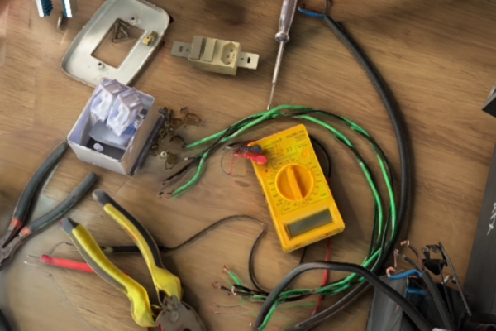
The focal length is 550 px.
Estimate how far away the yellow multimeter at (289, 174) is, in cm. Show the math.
Physical span ≈ 12.8 cm
Opposite edges: (274, 134), (315, 241)
Span in pixels = √((315 - 274)² + (241 - 134)²) = 115 px
Depth = focal length × physical span / span in pixels = 550 × 12.8 / 115 = 61.2 cm
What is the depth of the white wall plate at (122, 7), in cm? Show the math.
Physical span ≈ 13.0 cm
Opposite edges: (87, 85), (144, 0)
Span in pixels = √((144 - 87)² + (85 - 0)²) = 102 px
Depth = focal length × physical span / span in pixels = 550 × 13.0 / 102 = 70.1 cm
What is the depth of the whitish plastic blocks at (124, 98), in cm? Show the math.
Physical span ≈ 4.3 cm
Opposite edges: (107, 119), (134, 88)
Span in pixels = √((134 - 107)² + (119 - 88)²) = 41 px
Depth = focal length × physical span / span in pixels = 550 × 4.3 / 41 = 57.7 cm
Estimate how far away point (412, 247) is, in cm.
51.6
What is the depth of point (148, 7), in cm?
71.0
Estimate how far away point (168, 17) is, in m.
0.70
